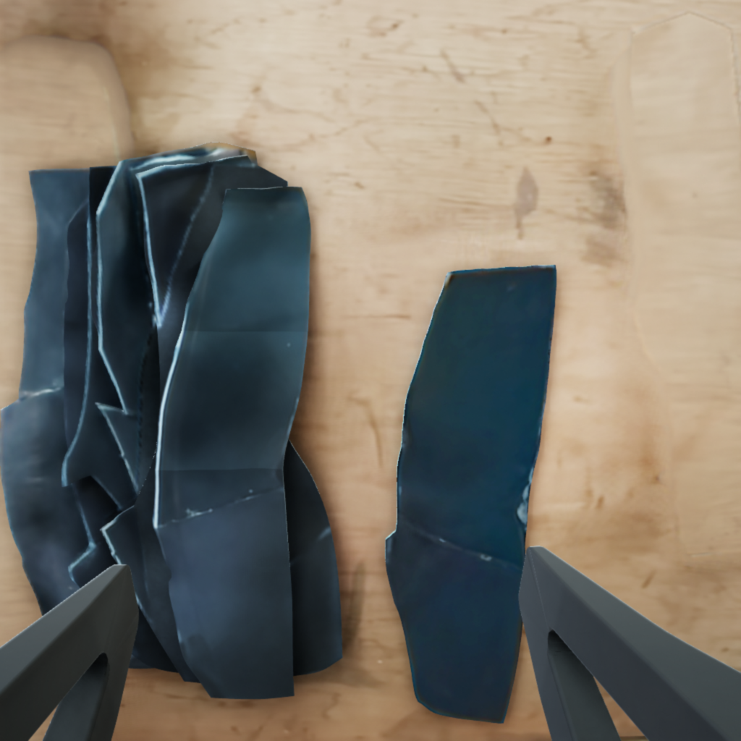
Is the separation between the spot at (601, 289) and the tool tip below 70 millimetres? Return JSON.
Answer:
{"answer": false}
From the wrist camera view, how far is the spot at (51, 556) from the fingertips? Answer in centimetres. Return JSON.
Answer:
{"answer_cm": 17.2}
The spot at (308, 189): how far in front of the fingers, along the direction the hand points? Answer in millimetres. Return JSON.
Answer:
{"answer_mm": 141}
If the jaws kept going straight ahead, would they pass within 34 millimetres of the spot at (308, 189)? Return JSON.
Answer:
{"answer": false}
